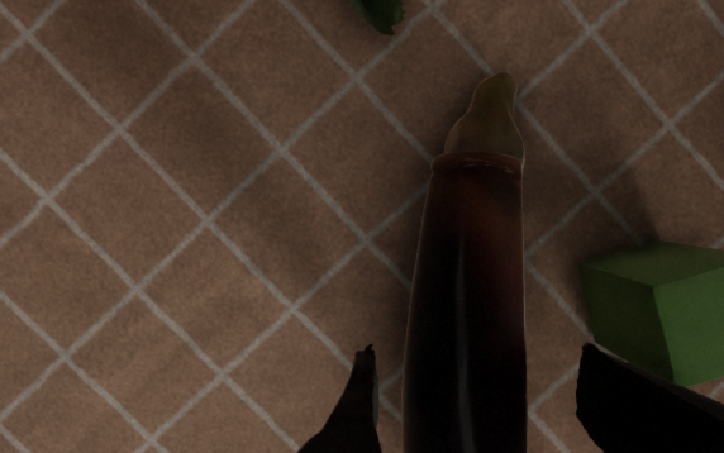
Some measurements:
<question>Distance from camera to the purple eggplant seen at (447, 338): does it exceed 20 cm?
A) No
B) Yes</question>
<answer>A) No</answer>
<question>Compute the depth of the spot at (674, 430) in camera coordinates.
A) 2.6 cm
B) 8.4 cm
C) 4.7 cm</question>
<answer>B) 8.4 cm</answer>
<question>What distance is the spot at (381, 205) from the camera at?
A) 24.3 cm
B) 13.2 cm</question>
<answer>B) 13.2 cm</answer>
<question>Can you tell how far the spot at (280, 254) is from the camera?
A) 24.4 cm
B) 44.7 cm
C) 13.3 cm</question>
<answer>C) 13.3 cm</answer>
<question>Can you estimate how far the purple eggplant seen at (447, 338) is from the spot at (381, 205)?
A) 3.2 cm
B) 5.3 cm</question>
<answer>B) 5.3 cm</answer>
